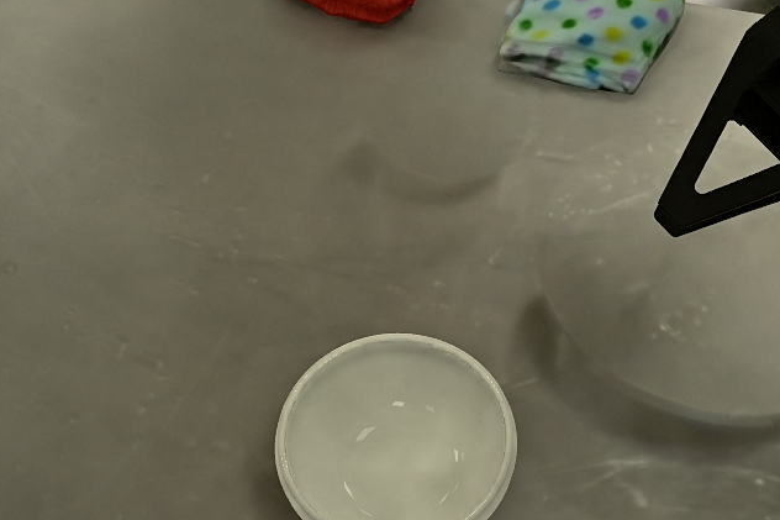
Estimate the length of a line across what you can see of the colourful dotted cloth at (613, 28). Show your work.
Actual size ≈ 11.3 cm
Edge pixels: (519, 10), (670, 40)
Apparent size = √((670 − 519)² + (40 − 10)²) = 154 px
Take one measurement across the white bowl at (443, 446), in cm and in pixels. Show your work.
Actual size ≈ 12.1 cm
Edge pixels: (275, 446), (516, 446)
Apparent size = 516 − 275 = 241 px
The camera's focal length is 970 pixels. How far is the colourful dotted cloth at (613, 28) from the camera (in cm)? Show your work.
Distance = focal length × actual size ÷ apparent size = 970 × 11.3 ÷ 154 = 71.2 cm
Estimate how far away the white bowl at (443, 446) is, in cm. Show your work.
Distance = focal length × actual size ÷ apparent size = 970 × 12.1 ÷ 241 = 48.7 cm
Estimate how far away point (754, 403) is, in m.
0.55
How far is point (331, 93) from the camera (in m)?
0.72
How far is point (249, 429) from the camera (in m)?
0.55
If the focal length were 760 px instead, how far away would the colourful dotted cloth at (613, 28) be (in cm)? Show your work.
Distance = focal length × actual size ÷ apparent size = 760 × 11.3 ÷ 154 = 55.8 cm
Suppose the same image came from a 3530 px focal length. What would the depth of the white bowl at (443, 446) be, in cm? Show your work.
Distance = focal length × actual size ÷ apparent size = 3530 × 12.1 ÷ 241 = 177.2 cm
